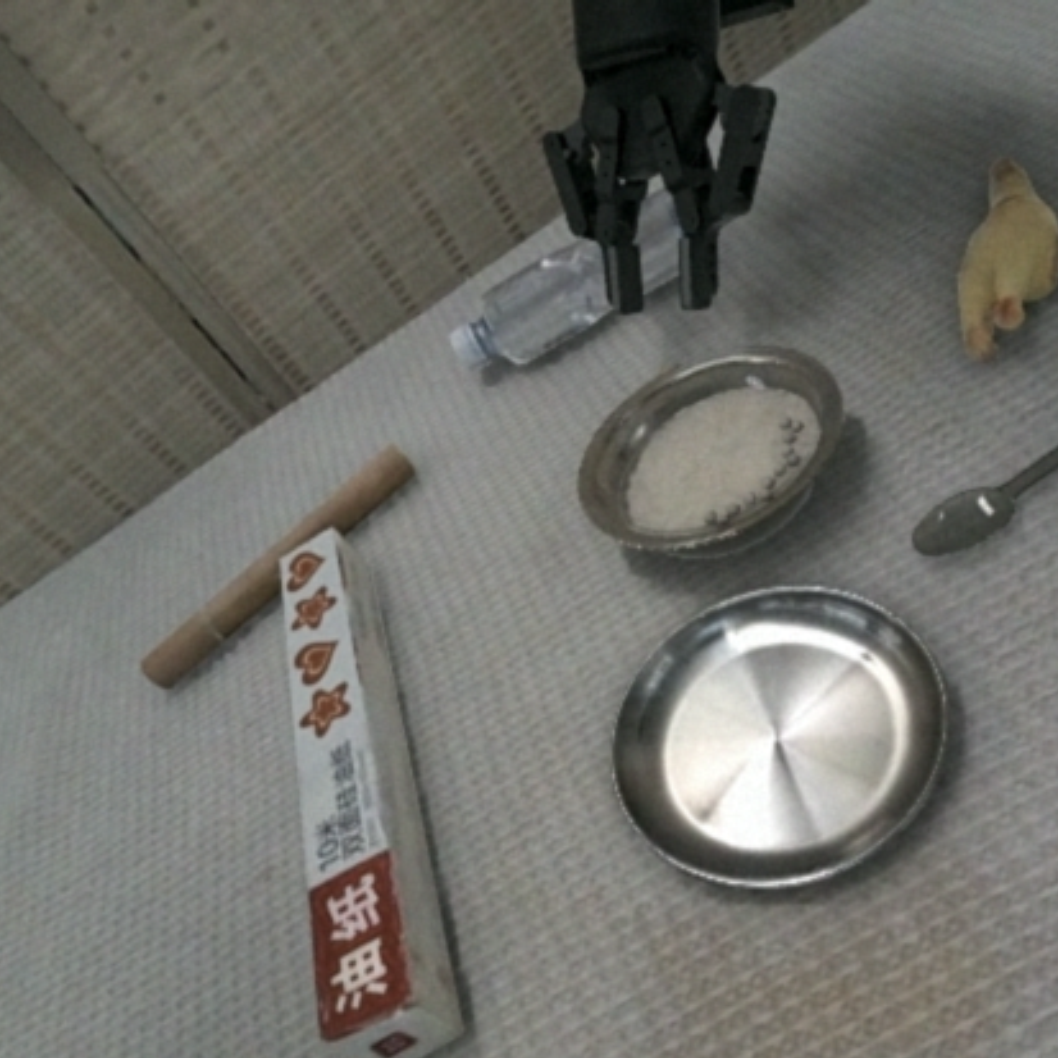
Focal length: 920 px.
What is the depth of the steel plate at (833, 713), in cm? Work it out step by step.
True span ~ 14.0 cm
Opposite edges: (609, 736), (950, 736)
Apparent span = 950 - 609 = 341 px
Depth = focal length * true span / apparent span = 920 * 14.0 / 341 = 37.8 cm
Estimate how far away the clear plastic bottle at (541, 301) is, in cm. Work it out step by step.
True span ~ 5.3 cm
Opposite edges: (523, 269), (564, 340)
Apparent span = sqrt((564 - 523)**2 + (340 - 269)**2) = 82 px
Depth = focal length * true span / apparent span = 920 * 5.3 / 82 = 59.5 cm
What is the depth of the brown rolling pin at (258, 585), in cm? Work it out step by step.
True span ~ 22.5 cm
Opposite edges: (149, 681), (406, 456)
Apparent span = sqrt((406 - 149)**2 + (681 - 456)**2) = 342 px
Depth = focal length * true span / apparent span = 920 * 22.5 / 342 = 60.5 cm
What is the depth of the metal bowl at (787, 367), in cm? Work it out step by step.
True span ~ 13.6 cm
Opposite edges: (586, 519), (842, 391)
Apparent span = sqrt((842 - 586)**2 + (519 - 391)**2) = 286 px
Depth = focal length * true span / apparent span = 920 * 13.6 / 286 = 43.7 cm
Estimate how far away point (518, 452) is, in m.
0.594
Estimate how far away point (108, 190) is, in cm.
72.5
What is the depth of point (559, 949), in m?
0.377
